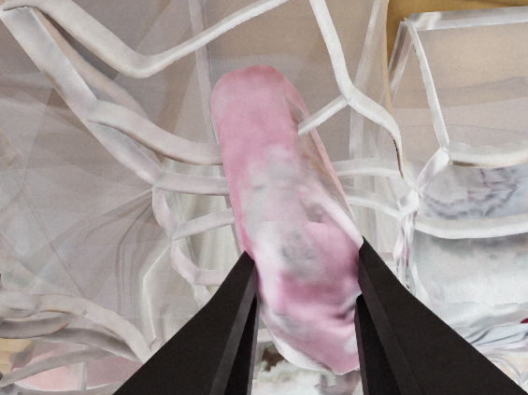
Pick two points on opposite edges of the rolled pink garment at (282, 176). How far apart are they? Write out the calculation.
True span ~ 11.2 cm
Edges: (250, 66), (339, 374)
Span in pixels = sqrt((339 - 250)**2 + (374 - 66)**2) = 321 px
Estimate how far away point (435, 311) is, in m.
0.18
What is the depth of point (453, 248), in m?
0.19
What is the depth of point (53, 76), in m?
0.12
